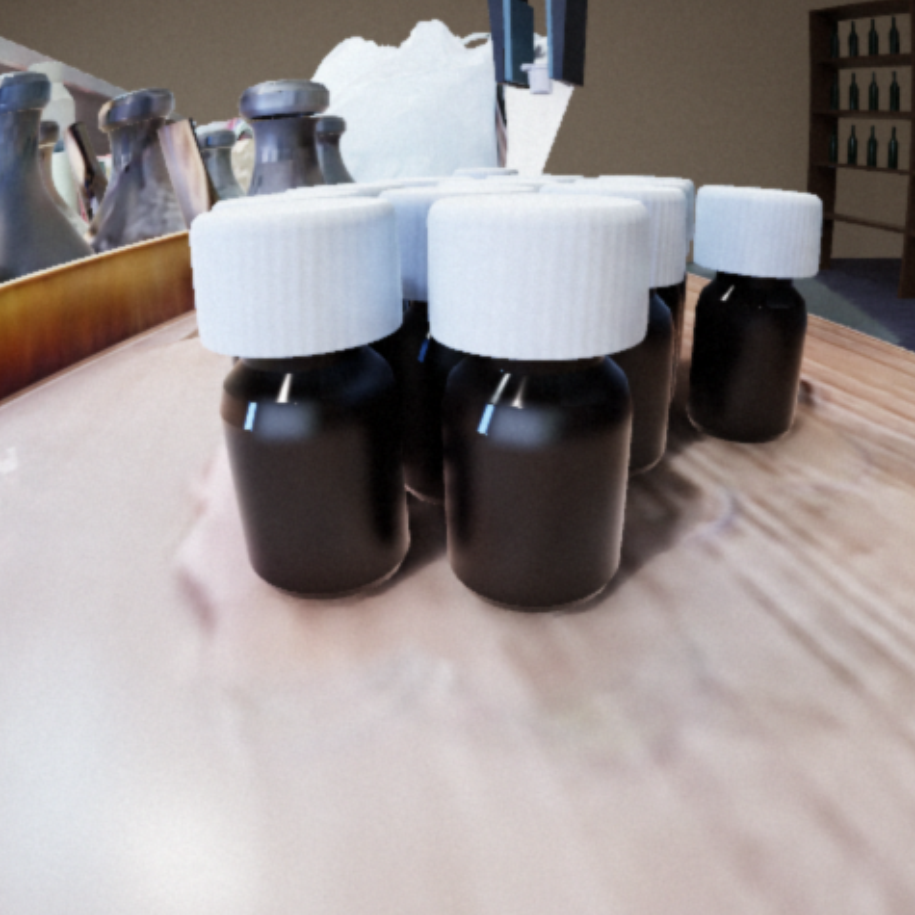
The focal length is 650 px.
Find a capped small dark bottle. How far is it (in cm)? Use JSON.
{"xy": [349, 440], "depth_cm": 7.8}
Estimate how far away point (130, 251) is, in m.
0.212
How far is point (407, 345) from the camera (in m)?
0.103
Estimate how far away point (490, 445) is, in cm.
7.5
